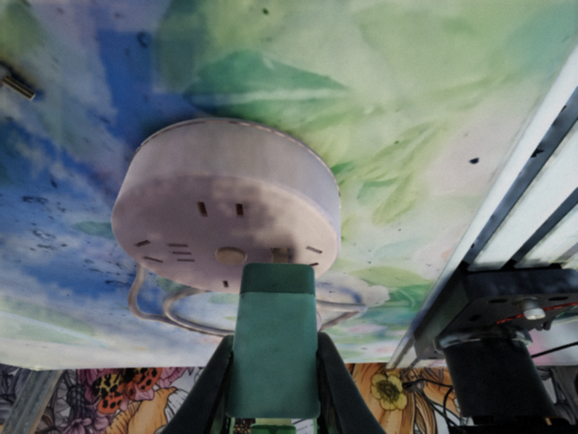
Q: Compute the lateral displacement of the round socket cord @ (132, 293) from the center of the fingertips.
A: 10.5 cm left
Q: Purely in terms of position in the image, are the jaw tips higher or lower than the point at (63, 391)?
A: higher
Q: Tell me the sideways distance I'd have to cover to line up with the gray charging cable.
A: 7.9 cm left
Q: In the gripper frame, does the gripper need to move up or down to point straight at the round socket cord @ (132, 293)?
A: down
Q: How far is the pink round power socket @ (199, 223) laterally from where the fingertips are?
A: 2.8 cm left
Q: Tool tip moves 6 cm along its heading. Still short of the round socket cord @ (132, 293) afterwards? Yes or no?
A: yes
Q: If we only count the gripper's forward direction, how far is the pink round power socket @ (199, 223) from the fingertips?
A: approximately 2.5 cm
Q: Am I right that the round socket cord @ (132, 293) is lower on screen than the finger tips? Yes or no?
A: no
